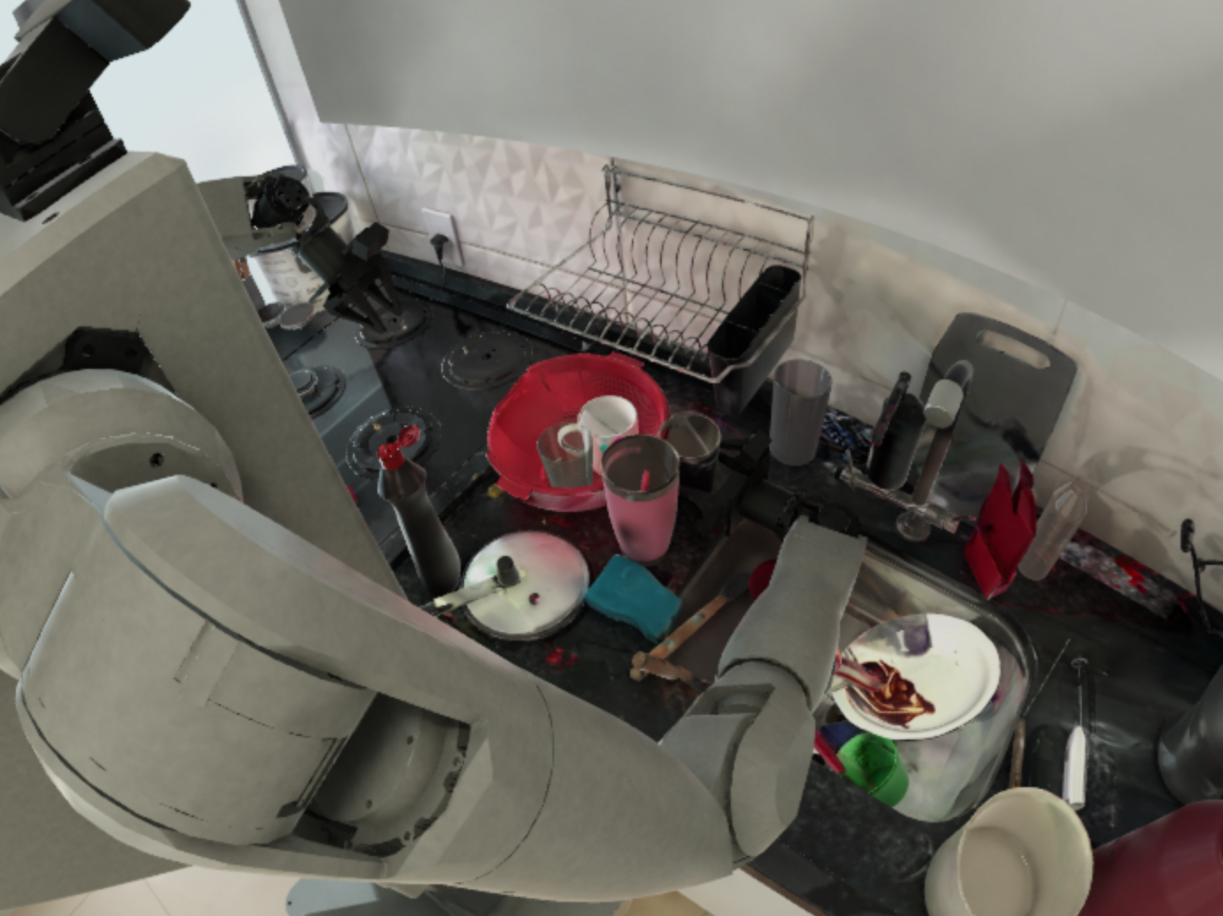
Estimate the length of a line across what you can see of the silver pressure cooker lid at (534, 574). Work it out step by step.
True span ≈ 17.3 cm
Endpoints: (480, 629), (569, 540)
Span in pixels = √((569 − 480)² + (629 − 540)²) = 126 px
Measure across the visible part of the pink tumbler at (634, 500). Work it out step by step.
True span ≈ 8.3 cm
Endpoints: (607, 500), (677, 500)
Span in pixels = 677 − 607 = 70 px
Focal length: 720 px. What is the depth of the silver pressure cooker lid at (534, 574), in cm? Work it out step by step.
Depth = focal length × true span / span in pixels = 720 × 17.3 / 126 = 98.9 cm
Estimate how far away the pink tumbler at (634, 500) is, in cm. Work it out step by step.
Depth = focal length × true span / span in pixels = 720 × 8.3 / 70 = 85.4 cm
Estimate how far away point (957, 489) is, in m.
0.849
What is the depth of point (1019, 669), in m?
0.763
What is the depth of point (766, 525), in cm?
86.5
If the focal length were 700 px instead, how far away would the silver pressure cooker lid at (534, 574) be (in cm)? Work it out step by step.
Depth = focal length × true span / span in pixels = 700 × 17.3 / 126 = 96.1 cm
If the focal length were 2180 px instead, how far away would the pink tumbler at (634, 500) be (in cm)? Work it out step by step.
Depth = focal length × true span / span in pixels = 2180 × 8.3 / 70 = 258.5 cm
